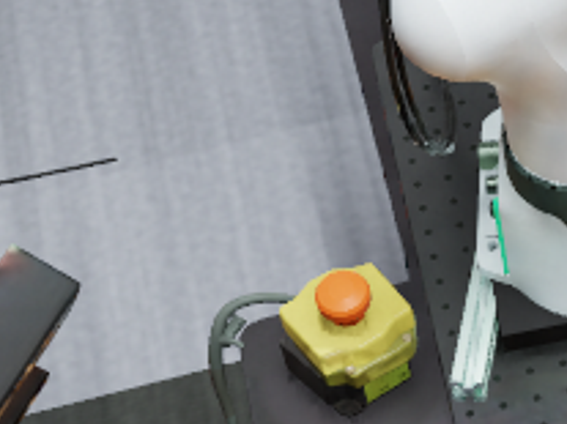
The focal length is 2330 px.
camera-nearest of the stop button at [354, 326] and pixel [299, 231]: the stop button at [354, 326]
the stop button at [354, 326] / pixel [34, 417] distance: 1.21 metres
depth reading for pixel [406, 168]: 1.88 metres
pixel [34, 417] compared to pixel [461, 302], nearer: pixel [461, 302]
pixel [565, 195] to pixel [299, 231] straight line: 1.37 metres
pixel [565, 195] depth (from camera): 1.61 metres
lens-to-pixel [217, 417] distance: 2.82 metres
